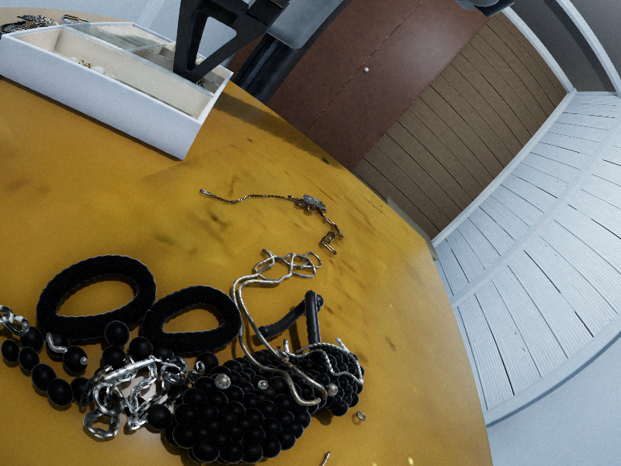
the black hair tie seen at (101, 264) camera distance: 61 millimeters
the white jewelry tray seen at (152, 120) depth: 114 millimeters
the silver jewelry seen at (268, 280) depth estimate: 111 millimeters
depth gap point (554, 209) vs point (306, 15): 759 millimeters
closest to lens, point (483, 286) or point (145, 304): point (145, 304)
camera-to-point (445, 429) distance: 110 millimeters
